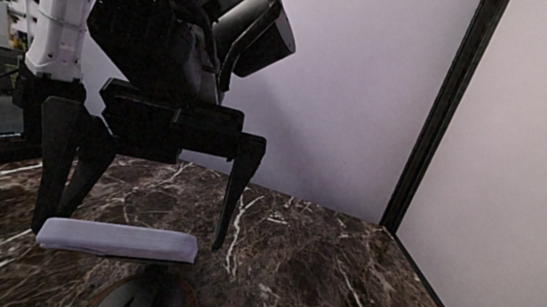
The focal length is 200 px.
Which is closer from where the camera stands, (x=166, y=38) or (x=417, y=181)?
(x=166, y=38)

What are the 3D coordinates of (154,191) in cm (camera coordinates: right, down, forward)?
(-22.1, 7.1, 37.1)

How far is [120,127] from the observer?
0.518ft

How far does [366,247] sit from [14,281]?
0.459 metres

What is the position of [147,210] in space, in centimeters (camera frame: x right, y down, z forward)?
(-19.9, 9.1, 31.5)

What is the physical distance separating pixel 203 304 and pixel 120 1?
0.812 ft

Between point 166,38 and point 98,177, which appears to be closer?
point 166,38

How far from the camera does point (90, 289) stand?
0.619ft

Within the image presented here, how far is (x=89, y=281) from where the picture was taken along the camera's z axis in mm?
195

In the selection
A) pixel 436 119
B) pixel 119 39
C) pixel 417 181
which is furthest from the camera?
pixel 417 181

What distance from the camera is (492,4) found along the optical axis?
15.40 inches

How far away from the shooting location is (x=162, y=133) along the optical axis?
0.162 metres

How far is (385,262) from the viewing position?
35.4 centimetres

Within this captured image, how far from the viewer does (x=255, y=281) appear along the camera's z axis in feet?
0.814

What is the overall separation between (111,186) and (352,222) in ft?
1.587

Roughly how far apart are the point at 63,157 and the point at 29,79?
0.388m

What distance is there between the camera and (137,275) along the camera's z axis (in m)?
0.204
